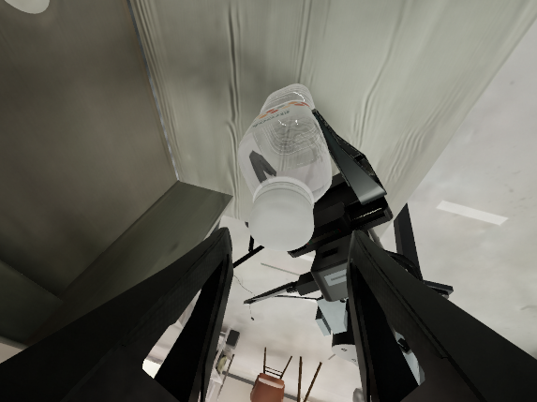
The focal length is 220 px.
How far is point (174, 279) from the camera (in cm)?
6.0
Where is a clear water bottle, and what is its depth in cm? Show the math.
Location: (277, 139)
Opposite edges: (240, 165), (325, 138)
Size in pixels = √((325 - 240)² + (165 - 138)²) = 89 px
True size ≈ 5.8 cm
Distance = focal length · true size / size in pixels = 220 · 5.8 / 89 = 14.3 cm
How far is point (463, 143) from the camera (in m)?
0.95
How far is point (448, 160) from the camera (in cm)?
101.9
